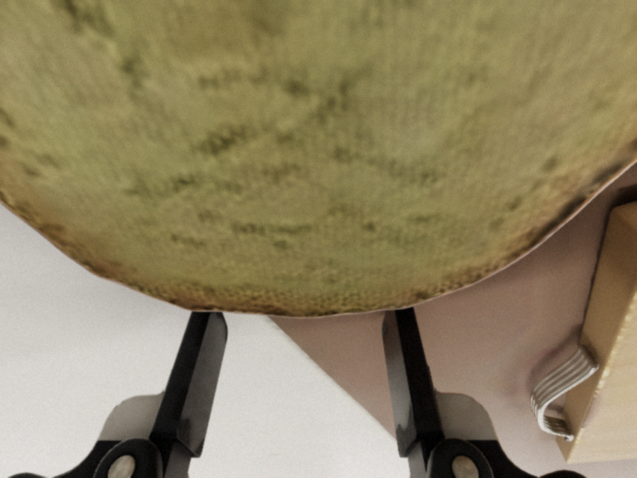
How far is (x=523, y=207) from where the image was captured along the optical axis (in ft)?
0.176

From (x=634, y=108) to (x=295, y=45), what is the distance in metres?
0.046

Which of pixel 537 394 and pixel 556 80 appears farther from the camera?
pixel 537 394

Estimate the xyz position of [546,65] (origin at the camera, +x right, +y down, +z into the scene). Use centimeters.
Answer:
(2.8, -2.1, 3.8)

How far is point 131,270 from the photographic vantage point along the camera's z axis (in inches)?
2.55

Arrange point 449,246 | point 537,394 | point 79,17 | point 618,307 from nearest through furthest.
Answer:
point 79,17 → point 449,246 → point 618,307 → point 537,394

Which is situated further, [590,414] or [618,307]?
[590,414]

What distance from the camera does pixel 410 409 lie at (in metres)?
0.073

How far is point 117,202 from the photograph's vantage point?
5.2 cm

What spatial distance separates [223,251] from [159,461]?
46mm

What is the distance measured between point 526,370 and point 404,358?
0.338 ft

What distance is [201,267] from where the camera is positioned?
6.4 centimetres

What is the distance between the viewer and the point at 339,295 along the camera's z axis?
0.234ft

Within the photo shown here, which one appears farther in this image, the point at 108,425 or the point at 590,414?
the point at 590,414

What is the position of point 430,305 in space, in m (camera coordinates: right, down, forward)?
(0.039, 0.023, 0.108)

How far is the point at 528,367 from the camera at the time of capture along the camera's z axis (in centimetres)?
14.2

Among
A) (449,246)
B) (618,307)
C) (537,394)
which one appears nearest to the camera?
(449,246)

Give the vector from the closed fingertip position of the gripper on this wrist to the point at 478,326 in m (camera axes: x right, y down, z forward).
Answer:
(0.066, 0.011, 0.013)

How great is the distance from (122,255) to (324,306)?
1.75 inches

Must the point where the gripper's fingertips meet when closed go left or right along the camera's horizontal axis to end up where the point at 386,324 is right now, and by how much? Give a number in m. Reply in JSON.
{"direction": "right", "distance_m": 0.027}

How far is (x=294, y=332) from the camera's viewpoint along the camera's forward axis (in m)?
0.122

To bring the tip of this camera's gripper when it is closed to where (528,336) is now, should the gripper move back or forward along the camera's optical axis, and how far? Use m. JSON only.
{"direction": "forward", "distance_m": 0.018}

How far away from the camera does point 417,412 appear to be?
7.1 centimetres

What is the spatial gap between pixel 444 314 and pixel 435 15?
0.325 feet

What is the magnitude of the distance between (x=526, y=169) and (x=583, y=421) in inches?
6.78

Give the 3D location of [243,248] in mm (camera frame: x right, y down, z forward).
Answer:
(-15, 2, 60)

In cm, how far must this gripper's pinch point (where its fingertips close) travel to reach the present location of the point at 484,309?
6.4
